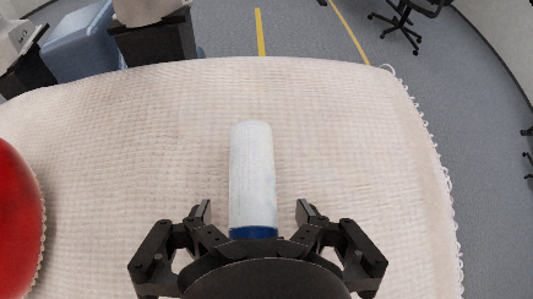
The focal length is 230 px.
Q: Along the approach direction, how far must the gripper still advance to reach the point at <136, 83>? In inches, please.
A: 5in
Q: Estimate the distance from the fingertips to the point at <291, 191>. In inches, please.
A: 2in
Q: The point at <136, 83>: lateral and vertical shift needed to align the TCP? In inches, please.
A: left: 7in, then up: 5in
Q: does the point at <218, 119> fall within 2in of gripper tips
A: no
